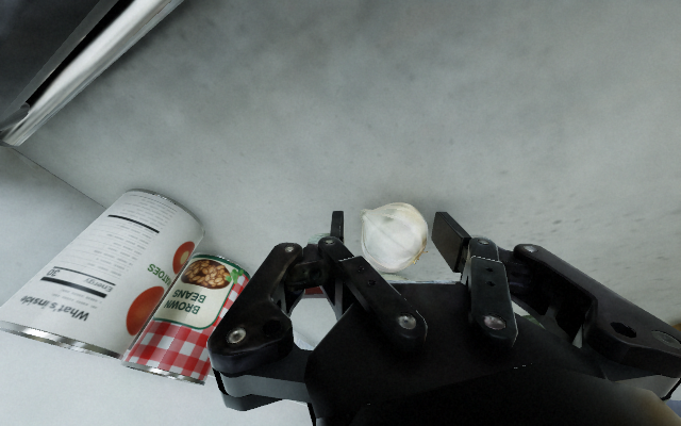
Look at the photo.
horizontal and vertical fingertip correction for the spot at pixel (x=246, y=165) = 9.6cm to the left, 3.6cm up
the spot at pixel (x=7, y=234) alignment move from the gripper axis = 28.9cm to the left, 1.8cm down
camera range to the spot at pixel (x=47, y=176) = 21.2cm
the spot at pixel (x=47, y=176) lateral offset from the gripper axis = 28.7cm to the left
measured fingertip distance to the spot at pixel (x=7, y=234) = 29.0cm
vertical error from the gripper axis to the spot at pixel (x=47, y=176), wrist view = 1.7cm up
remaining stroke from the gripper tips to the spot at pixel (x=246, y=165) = 1.3cm
